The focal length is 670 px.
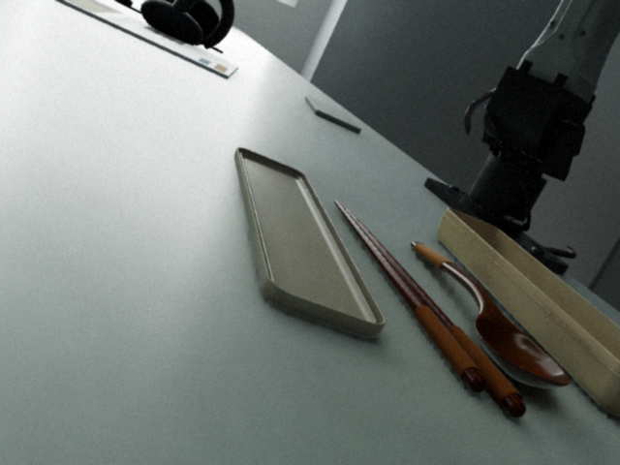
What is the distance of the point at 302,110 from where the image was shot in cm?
92.2

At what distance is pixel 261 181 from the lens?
0.431 m

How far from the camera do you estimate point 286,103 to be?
0.921 meters

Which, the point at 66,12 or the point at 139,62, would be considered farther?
the point at 66,12

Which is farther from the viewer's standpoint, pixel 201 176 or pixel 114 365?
pixel 201 176

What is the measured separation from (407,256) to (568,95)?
0.928ft

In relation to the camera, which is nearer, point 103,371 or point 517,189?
point 103,371

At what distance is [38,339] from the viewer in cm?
17.5

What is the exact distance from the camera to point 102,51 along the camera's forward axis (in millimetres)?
640

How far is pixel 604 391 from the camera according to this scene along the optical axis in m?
0.319

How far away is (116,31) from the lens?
2.717 ft

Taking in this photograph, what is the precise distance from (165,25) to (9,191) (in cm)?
76.4

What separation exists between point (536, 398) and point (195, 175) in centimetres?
21.5

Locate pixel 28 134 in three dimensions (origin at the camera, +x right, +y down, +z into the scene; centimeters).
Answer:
(-13.6, -4.8, 32.3)

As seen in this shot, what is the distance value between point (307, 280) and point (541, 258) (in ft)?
1.214

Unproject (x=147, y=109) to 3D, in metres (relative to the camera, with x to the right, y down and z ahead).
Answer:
(-0.119, -0.090, 0.492)

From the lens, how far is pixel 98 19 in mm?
841

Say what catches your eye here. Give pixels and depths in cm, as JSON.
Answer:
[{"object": "brown wooden chopstick", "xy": [476, 379], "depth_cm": 26.9}, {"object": "brown wooden spoon", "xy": [508, 352], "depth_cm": 32.7}, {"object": "cutlery case lid", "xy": [322, 290], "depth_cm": 29.6}, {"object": "printed magazine", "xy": [191, 52], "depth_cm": 92.4}, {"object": "grey rectangular slab", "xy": [338, 114], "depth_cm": 100.2}]
